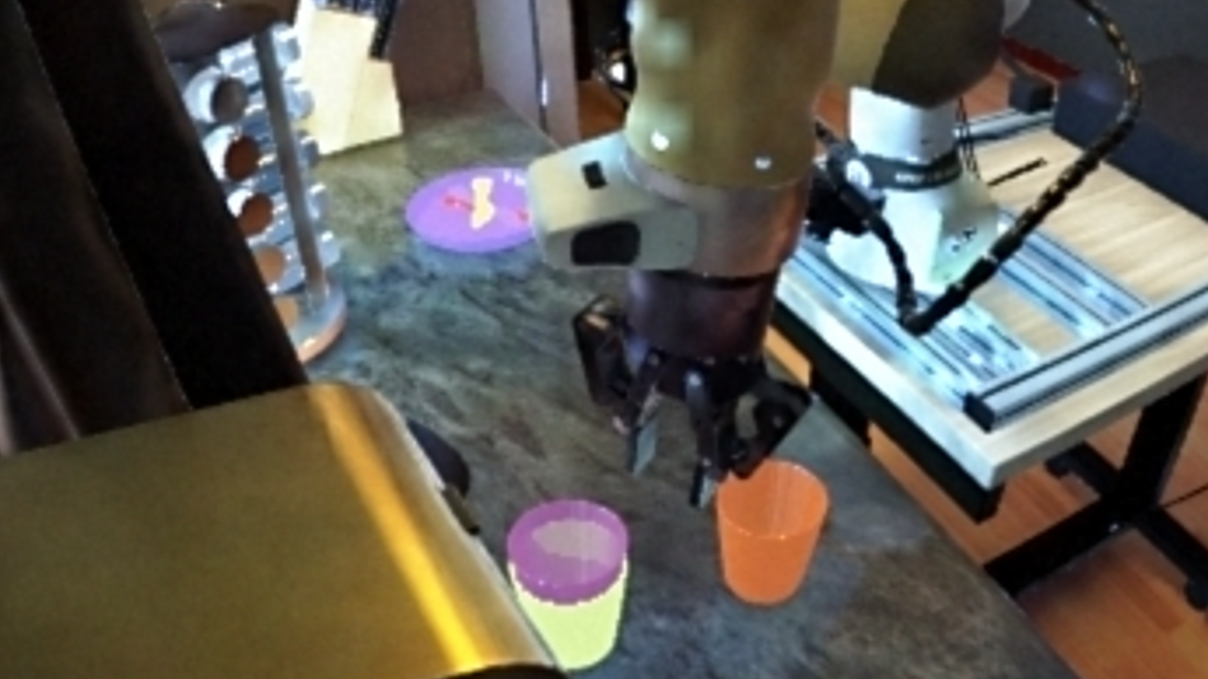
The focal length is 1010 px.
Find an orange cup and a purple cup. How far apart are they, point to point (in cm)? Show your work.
Orange cup: pixel (779, 516), depth ≈ 71.7 cm
Purple cup: pixel (589, 547), depth ≈ 67.7 cm
Difference across the image ≈ 14.5 cm
Depth difference = 71.7 − 67.7 = 4.0 cm
Straight-line distance = √(difference across the image² + depth difference²) = √(14.5² + 4.0²) = 15.0 cm
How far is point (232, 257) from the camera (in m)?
0.599
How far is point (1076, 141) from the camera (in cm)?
131.2
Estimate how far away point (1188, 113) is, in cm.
119.5
